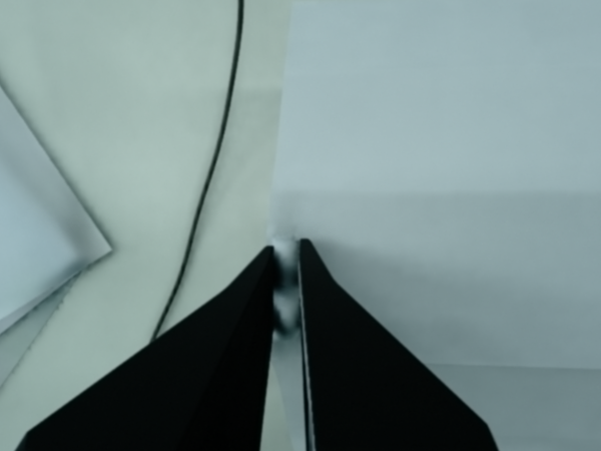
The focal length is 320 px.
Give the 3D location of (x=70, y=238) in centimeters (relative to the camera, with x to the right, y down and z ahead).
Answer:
(-20.2, 1.2, 28.8)

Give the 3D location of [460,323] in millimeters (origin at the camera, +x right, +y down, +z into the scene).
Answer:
(54, 33, 108)

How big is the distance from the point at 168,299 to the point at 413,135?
0.261 m

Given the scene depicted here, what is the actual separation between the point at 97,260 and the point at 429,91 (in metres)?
0.303

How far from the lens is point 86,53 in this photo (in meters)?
0.281

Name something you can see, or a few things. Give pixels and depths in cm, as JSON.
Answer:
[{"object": "black cable", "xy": [240, 13], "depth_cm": 21.6}]

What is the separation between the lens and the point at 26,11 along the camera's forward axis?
0.278m

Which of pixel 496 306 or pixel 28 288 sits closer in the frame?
pixel 496 306

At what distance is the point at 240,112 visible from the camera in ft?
0.931

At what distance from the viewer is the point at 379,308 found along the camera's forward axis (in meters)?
0.110

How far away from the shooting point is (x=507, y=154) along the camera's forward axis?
0.109 m

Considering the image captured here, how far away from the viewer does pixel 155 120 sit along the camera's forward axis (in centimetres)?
28.5

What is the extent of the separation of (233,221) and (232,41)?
0.505ft

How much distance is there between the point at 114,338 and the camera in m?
0.303

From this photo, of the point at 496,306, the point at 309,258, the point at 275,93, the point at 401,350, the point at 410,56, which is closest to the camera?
the point at 401,350

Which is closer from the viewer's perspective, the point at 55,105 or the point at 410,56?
the point at 410,56

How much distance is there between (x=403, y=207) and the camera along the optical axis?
106 millimetres

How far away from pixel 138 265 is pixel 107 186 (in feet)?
0.249
